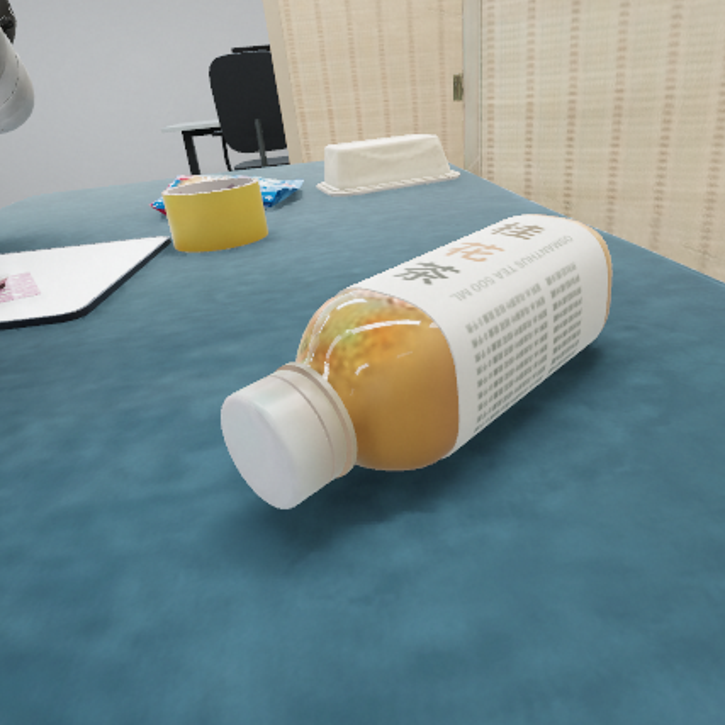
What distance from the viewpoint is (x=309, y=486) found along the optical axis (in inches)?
6.92

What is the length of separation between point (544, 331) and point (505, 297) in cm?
2.7

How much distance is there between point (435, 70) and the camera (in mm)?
1334

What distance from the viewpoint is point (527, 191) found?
869 mm

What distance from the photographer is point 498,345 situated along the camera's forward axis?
0.20 m

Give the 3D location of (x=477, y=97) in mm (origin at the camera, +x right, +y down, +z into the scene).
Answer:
(173, -395, 867)

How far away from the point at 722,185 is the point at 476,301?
0.67m

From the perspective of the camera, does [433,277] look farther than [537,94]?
No

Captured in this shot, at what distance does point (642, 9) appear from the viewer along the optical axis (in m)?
0.68

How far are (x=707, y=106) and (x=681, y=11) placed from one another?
0.12 meters

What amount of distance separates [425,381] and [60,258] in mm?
485

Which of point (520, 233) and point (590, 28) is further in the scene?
point (590, 28)

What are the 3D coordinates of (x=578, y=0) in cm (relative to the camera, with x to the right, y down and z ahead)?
(27.8, -46.6, 72.9)

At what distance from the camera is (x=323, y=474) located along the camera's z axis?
0.583ft

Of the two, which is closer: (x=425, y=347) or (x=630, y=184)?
(x=425, y=347)

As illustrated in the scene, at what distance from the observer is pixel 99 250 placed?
577mm

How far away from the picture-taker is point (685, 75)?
2.232 feet

